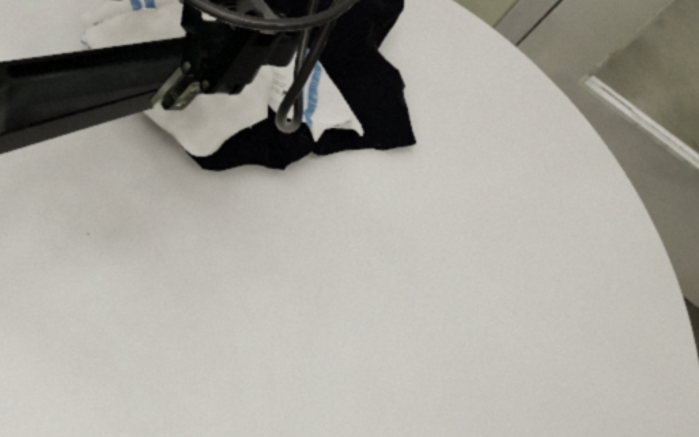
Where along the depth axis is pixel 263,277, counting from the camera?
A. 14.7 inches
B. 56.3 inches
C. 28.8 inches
C
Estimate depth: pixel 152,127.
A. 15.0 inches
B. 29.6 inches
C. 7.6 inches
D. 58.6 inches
B
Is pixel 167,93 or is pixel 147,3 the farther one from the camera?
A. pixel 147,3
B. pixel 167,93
A
